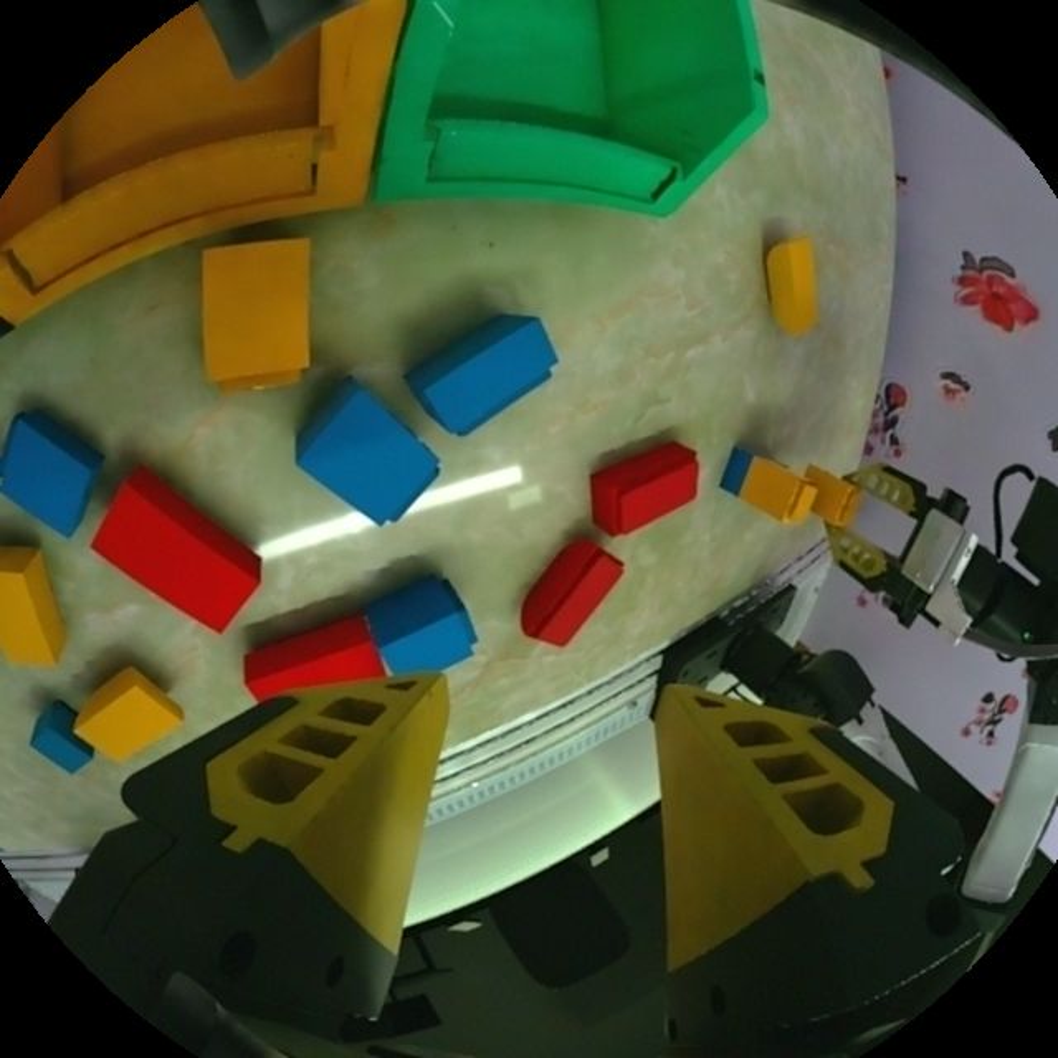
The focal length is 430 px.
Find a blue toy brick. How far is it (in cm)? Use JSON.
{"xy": [457, 386], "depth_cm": 13.4}
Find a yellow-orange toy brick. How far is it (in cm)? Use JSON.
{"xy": [247, 318], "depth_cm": 9.1}
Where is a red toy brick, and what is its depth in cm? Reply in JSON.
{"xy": [185, 546], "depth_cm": 11.5}
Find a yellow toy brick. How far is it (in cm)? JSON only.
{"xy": [126, 726], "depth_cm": 12.3}
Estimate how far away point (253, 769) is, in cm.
4.4
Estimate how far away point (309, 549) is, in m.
0.166
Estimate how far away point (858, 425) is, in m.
0.400
